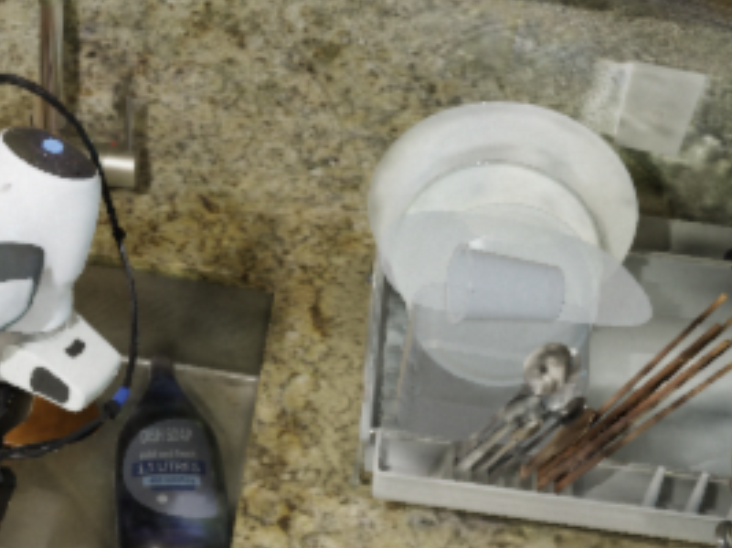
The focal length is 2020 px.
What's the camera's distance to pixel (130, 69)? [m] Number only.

2.09

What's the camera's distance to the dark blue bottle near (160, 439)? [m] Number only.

2.07

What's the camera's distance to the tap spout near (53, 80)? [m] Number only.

2.03

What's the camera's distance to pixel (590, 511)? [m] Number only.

1.86

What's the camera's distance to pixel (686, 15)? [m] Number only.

1.98

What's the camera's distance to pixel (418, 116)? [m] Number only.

2.10

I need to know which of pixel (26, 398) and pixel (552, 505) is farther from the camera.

pixel (552, 505)

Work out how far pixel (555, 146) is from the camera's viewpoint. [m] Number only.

1.94

